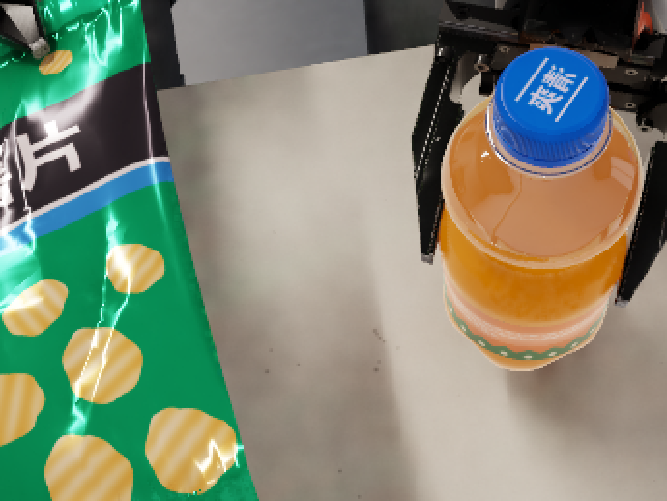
- Estimate, in the real 3D scene, the distance from point (190, 335) to the orange soda bottle at pixel (522, 236). Use millimeters.
- Best guess: 98 mm.
- what is distance between point (627, 414) and point (550, 432)
Use millimeters.
- The distance is about 32 mm.
- does the orange soda bottle at pixel (522, 236) exceed 130 mm in distance from the camera
Yes or no?
- yes
- Can you estimate how far point (2, 76) is from point (343, 480)? Use millimeters.
- 203 mm
- Point (627, 414) is how far from the camera? Use millimeters.
- Depth: 401 mm.
